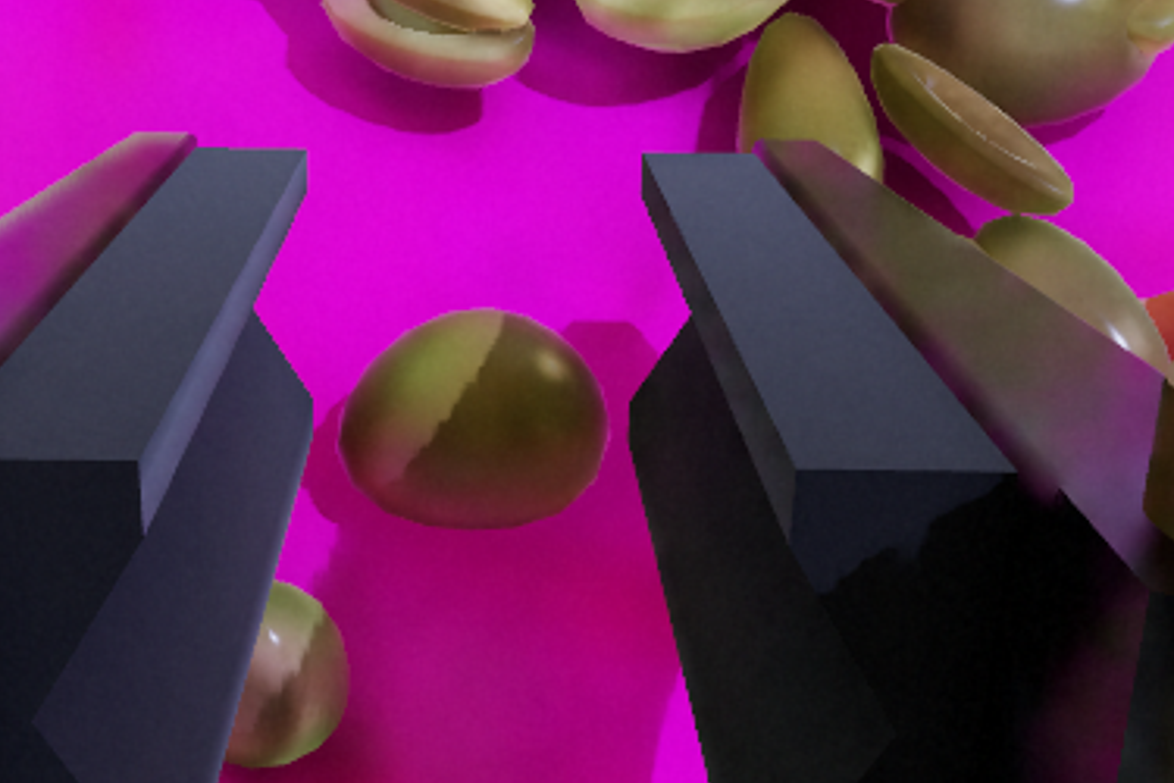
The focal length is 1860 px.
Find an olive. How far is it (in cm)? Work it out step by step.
Position in the image: (502, 383)
Edges: (338, 418), (609, 418)
Apparent span = 609 - 338 = 271 px
Actual span ≈ 1.9 cm
Depth = focal length · actual span / apparent span = 1860 · 1.9 / 271 = 13.0 cm
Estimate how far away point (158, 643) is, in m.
0.082
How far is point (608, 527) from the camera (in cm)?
13.4
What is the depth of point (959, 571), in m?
0.065
